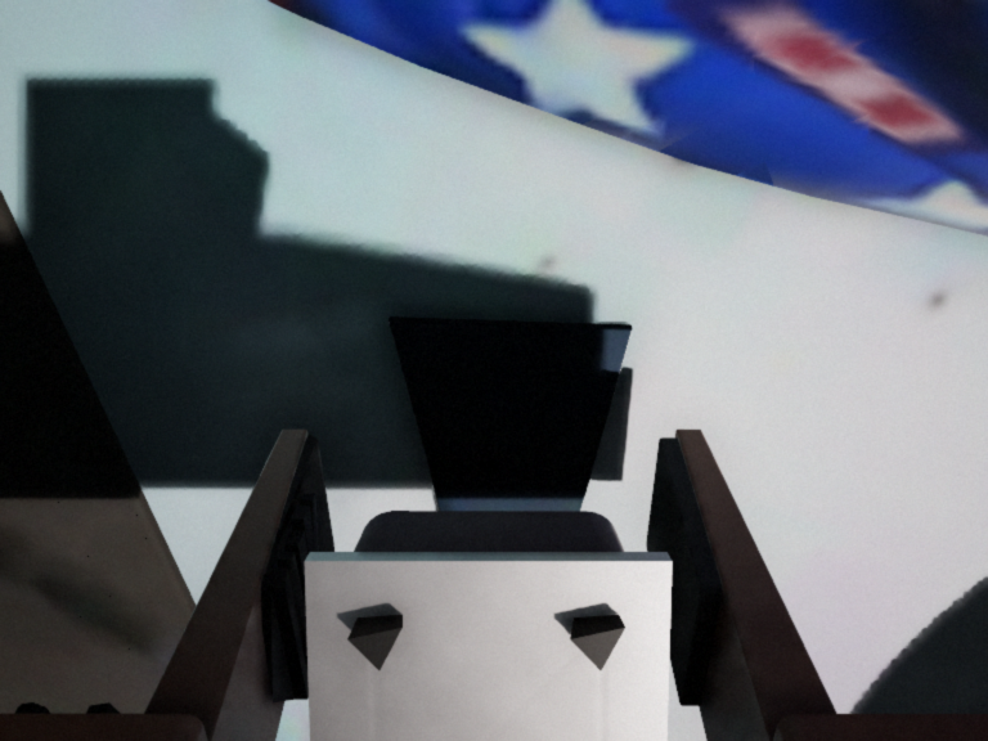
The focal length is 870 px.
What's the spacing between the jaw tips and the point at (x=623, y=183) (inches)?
Estimated at 2.3 inches.

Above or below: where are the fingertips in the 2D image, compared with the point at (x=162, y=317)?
The fingertips appear below the point at (x=162, y=317) in the 2D image.

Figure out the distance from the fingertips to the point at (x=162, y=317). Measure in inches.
roughly 2.7 inches

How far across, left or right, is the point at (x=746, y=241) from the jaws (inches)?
My estimate is 1.7 inches right.

